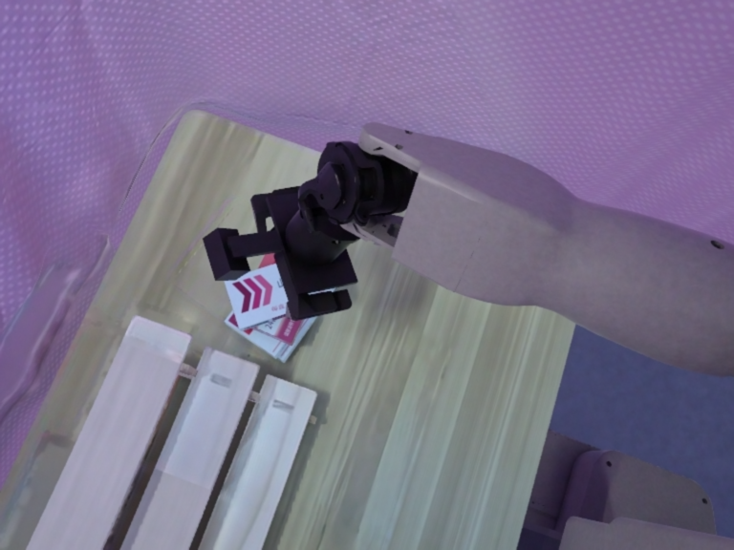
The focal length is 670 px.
Q1. The red pill box at (280,328) is it farther from camera than the spot at pixel (136,541)? Return a boolean.
A1. True

Q2. Can you tell how far the wooden tiered shelf at (242,499) is from the camera?
A2. 29.9 inches.

Q3. I'd like the distance from the camera to the spot at pixel (212,257).
A3. 23.5 inches.

Q4. Say the depth of the spot at pixel (170,530).
A4. 27.3 inches.

Q5. How far is the spot at pixel (321,174) from where the picture was taken?
A5. 21.2 inches.

Q6. Estimate how far from the lens the spot at pixel (599,505) is.
A6. 45.9 inches.

